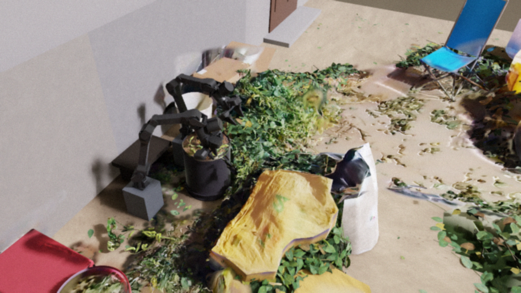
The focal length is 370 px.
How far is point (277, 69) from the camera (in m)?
2.819
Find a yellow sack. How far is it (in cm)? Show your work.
Location: (310, 217)
Edges: (243, 280), (315, 174)
Size in pixels = √((315 − 243)² + (280 − 174)²) = 128 px
Actual size ≈ 58.2 cm
Distance from the camera = focal length × actual size / size in pixels = 370 × 58.2 / 128 = 168.2 cm
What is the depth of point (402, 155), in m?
2.585
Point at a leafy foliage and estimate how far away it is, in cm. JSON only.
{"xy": [289, 156], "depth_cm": 209.1}
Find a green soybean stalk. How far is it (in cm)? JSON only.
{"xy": [113, 226], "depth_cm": 190.1}
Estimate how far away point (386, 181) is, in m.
2.373
